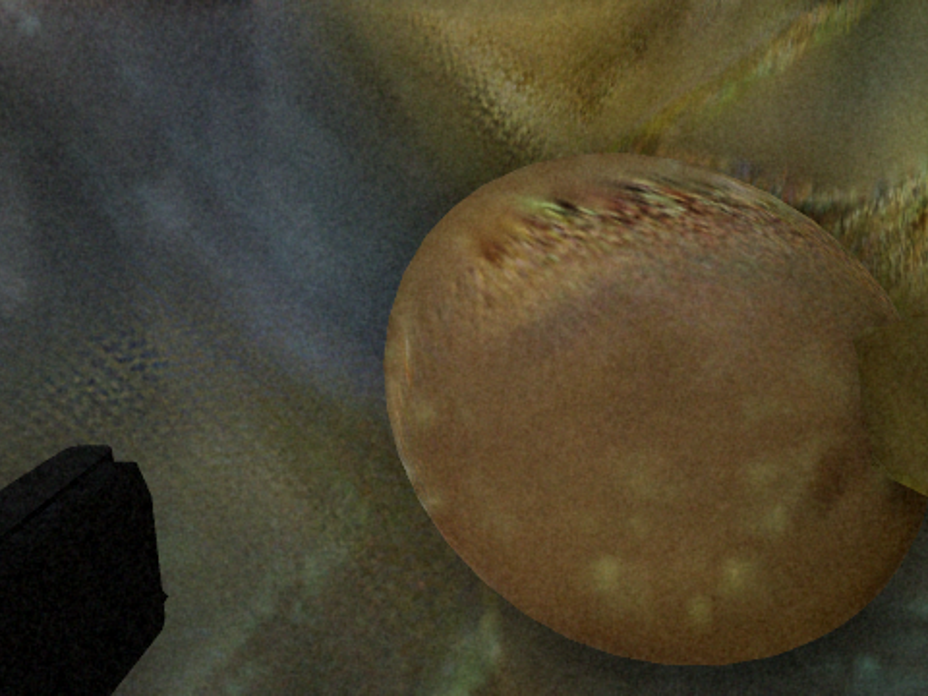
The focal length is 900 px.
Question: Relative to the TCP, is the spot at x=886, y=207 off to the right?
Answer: Yes

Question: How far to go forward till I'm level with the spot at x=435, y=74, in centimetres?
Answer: 4.8

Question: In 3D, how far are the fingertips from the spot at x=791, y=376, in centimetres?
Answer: 2.0

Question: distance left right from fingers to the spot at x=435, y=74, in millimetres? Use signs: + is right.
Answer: -22

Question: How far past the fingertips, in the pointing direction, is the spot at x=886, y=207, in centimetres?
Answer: 4.0

